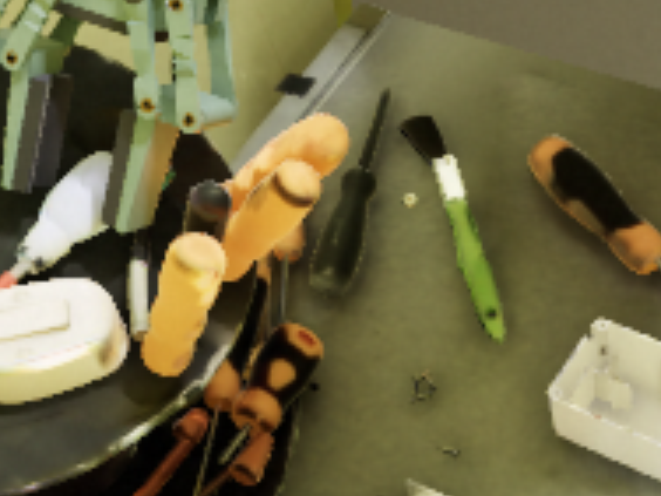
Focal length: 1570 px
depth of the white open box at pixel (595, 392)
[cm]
The white open box at pixel (595, 392) sits about 81.2cm away.
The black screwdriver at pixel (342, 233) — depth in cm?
Its depth is about 89.2cm.
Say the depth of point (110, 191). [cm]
I'd say 65.8cm.
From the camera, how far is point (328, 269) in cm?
Its depth is about 87.8cm.
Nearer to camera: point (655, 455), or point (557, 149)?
Point (655, 455) is the nearer one.
